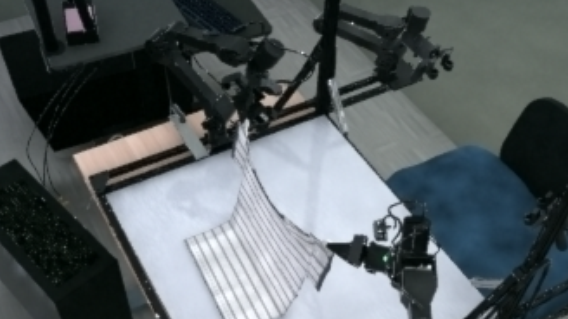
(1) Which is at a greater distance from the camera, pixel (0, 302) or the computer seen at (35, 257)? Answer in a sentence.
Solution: That's pixel (0, 302).
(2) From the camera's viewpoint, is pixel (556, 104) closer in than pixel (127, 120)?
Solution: Yep.
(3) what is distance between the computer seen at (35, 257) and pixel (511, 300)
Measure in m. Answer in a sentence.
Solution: I'd say 1.38 meters.
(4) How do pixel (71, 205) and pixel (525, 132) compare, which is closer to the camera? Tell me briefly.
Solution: Going with pixel (525, 132).
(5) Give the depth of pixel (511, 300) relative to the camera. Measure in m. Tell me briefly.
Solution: Roughly 1.60 meters from the viewpoint.
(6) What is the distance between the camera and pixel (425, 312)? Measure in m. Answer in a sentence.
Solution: Its depth is about 1.28 meters.
